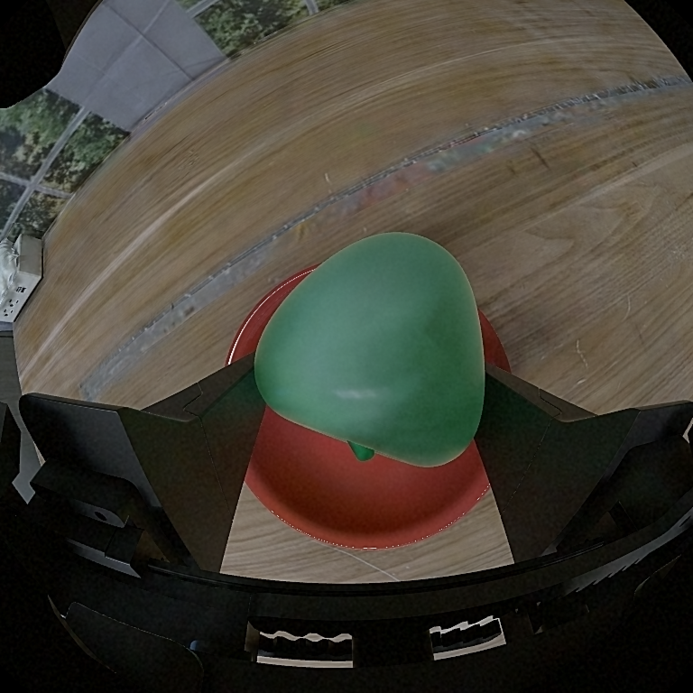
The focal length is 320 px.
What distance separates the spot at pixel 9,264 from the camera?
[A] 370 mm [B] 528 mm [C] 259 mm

C

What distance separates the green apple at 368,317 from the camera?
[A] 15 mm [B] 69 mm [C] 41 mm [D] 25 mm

B

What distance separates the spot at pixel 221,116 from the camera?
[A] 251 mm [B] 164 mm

A

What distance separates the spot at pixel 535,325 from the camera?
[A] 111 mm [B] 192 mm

B

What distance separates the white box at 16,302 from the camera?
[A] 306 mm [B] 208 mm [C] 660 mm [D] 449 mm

A

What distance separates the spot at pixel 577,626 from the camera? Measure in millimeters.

15 mm

